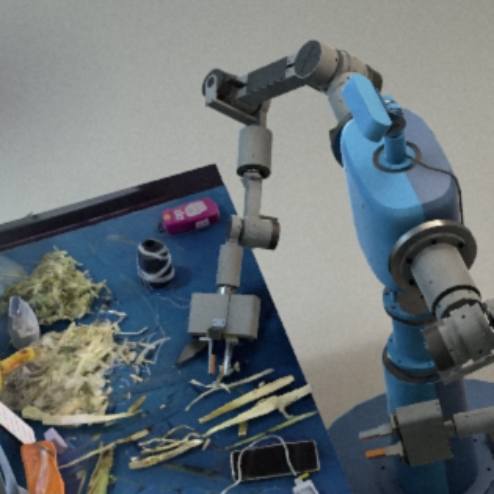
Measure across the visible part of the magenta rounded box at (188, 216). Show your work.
Physical size ~ 13.8 cm
Opposite edges: (158, 226), (217, 208)
Size in pixels = sqrt((217 - 158)**2 + (226 - 208)**2) = 62 px
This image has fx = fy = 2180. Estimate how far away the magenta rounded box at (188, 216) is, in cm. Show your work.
Depth = focal length * physical size / size in pixels = 2180 * 13.8 / 62 = 485.2 cm
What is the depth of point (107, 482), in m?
4.270
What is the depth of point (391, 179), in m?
4.039
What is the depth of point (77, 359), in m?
4.503
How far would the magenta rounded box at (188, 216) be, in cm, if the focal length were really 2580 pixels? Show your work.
Depth = focal length * physical size / size in pixels = 2580 * 13.8 / 62 = 574.3 cm
